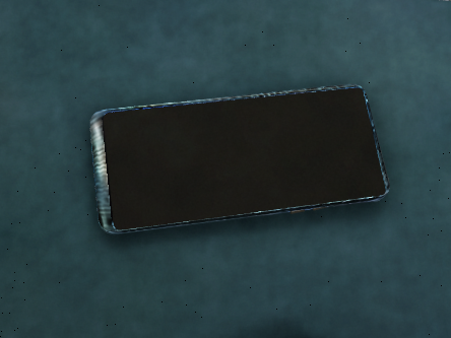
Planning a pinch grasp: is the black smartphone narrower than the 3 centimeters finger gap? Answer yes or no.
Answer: No.
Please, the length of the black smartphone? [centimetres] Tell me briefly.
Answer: 17 centimeters or so.
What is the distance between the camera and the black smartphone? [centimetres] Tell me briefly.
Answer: Somewhere near 30 centimeters.
